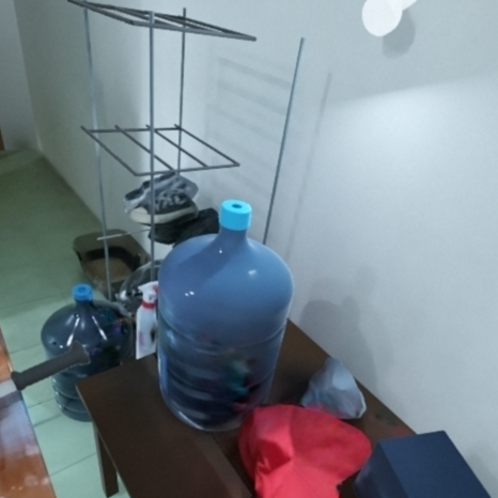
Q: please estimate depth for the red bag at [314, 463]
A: 76.8 centimeters
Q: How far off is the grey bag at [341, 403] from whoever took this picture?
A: 94.6 centimeters
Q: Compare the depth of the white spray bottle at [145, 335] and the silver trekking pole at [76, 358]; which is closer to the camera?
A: the silver trekking pole
